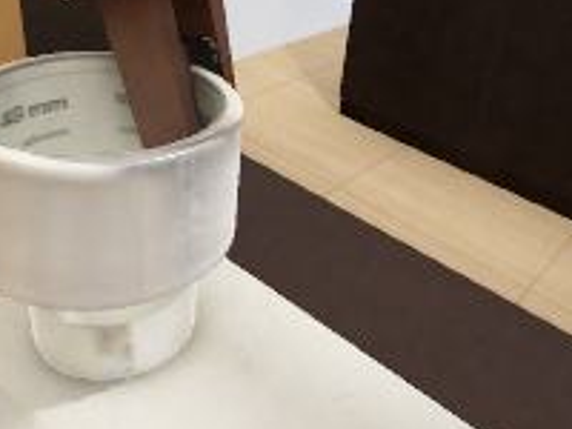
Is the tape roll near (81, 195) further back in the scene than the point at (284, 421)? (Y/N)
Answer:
N
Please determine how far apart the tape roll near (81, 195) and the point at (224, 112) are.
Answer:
5.3 centimeters
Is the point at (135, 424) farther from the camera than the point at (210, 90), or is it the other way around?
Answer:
The point at (135, 424)
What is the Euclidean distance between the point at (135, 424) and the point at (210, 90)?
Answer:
23.3 centimeters
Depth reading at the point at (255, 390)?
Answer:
39.9 centimeters
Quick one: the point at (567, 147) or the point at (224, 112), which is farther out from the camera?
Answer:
The point at (567, 147)
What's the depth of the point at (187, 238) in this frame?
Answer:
18.7 centimeters
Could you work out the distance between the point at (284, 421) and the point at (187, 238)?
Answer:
22.7 centimeters
